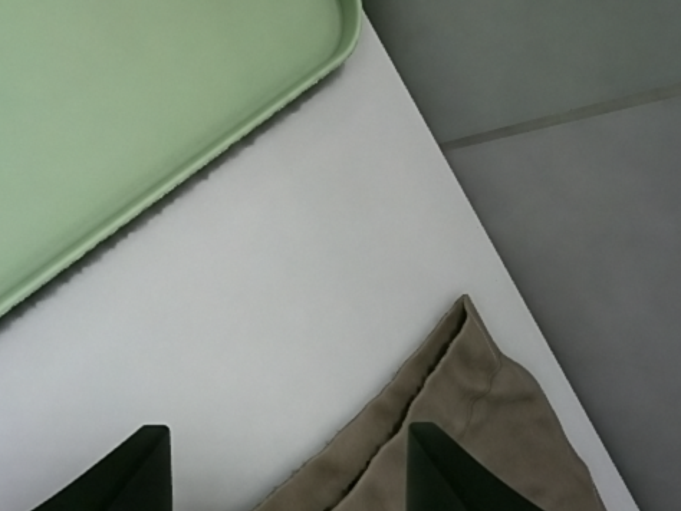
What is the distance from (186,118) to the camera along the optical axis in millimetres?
242

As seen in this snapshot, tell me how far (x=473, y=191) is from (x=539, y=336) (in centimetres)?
10.6

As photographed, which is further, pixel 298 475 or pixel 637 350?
pixel 637 350

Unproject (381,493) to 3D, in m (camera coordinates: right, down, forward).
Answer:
(0.019, 0.112, 0.286)

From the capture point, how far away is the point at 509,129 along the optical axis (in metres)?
0.32

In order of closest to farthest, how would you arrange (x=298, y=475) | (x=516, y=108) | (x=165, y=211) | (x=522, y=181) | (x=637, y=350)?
(x=165, y=211)
(x=298, y=475)
(x=516, y=108)
(x=522, y=181)
(x=637, y=350)

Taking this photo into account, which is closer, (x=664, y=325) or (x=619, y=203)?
(x=619, y=203)

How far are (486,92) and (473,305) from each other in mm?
119

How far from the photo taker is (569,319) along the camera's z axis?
1.237 feet

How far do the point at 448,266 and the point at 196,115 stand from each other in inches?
6.68

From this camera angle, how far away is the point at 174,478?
0.785 feet

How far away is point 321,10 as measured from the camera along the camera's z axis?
28.7cm

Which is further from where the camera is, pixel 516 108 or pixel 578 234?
pixel 578 234

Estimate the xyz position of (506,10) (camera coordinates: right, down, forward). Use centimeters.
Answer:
(7.6, -11.3, 26.8)

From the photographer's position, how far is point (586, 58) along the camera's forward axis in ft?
0.85

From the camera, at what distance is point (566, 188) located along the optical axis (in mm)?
311

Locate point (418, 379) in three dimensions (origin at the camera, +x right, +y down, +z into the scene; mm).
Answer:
(41, 65, 316)

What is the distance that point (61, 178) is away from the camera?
0.693 feet

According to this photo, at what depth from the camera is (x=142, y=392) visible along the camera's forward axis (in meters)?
0.23

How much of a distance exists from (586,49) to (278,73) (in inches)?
5.38

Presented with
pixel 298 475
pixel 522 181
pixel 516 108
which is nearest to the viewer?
pixel 298 475

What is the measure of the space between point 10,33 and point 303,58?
13.1 cm

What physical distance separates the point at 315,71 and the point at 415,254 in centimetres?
11.4
